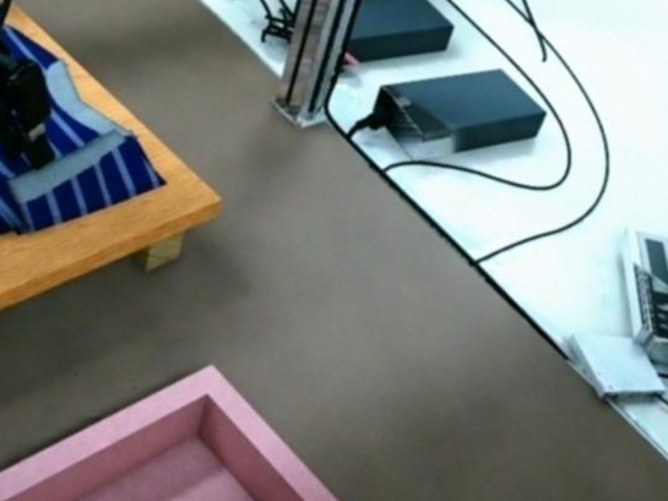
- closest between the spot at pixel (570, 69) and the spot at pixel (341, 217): the spot at pixel (341, 217)
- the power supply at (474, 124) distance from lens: 51.6 inches
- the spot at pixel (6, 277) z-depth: 35.9 inches
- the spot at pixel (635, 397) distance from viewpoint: 43.6 inches
